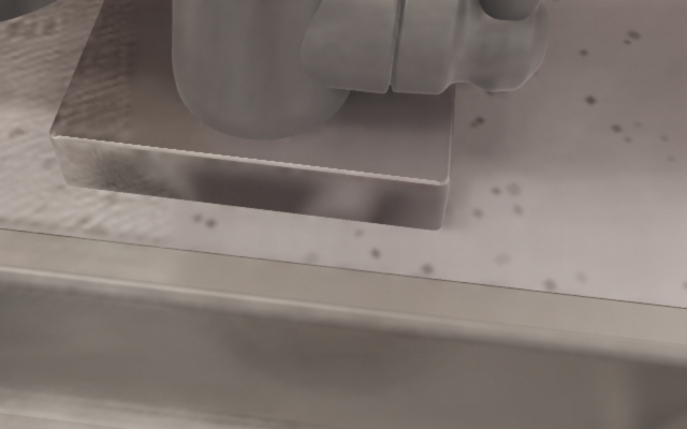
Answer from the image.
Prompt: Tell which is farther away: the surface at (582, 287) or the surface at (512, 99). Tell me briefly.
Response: The surface at (512, 99) is further.

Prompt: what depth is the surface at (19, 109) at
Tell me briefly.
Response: Its depth is about 19.0 cm.

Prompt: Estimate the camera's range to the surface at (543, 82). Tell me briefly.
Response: Approximately 20.1 cm.

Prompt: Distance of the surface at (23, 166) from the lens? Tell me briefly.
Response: Approximately 18.1 cm.

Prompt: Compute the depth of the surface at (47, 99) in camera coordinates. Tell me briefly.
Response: Looks like 19.2 cm.

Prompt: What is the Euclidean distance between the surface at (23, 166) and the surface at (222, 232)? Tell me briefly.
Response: 5.4 cm

